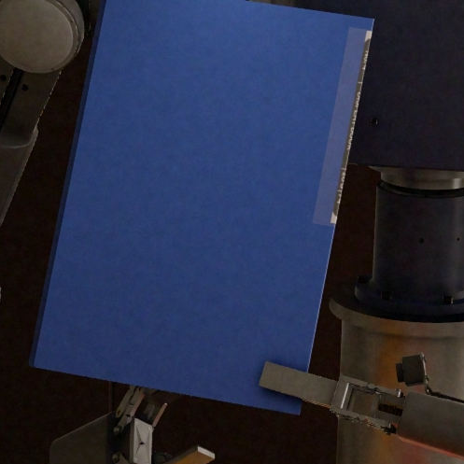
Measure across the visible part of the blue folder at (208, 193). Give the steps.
Physical span ≈ 24.5 cm
Edges: (67, 167), (336, 218)
Span in pixels = √((336 - 67)² + (218 - 167)²) = 274 px
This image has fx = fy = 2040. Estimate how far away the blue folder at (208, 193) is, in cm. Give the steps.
Distance = focal length × physical span / span in pixels = 2040 × 24.5 / 274 = 182.4 cm
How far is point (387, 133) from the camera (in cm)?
194.4
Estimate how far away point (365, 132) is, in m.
1.95
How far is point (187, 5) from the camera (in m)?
1.80
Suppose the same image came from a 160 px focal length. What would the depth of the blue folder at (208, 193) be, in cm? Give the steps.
Distance = focal length × physical span / span in pixels = 160 × 24.5 / 274 = 14.3 cm
